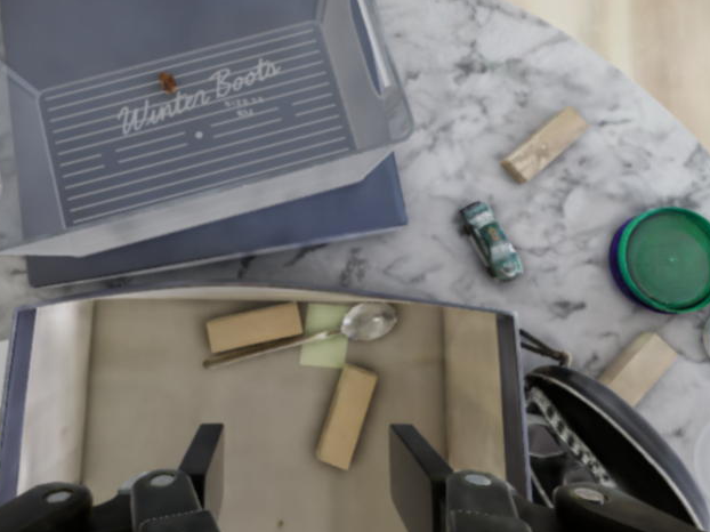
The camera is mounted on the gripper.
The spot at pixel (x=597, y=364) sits 17.4 inches from the camera.
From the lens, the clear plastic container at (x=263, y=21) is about 13.5 inches away.
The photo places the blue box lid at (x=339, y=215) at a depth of 14.7 inches.
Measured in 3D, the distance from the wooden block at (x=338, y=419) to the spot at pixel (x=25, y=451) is 8.7 inches.
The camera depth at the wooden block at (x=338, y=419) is 15.1 inches.
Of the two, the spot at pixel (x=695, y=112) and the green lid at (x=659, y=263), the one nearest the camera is the green lid at (x=659, y=263).
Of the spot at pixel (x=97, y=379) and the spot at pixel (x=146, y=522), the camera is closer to the spot at pixel (x=146, y=522).
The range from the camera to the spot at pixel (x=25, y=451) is 10.9 inches.
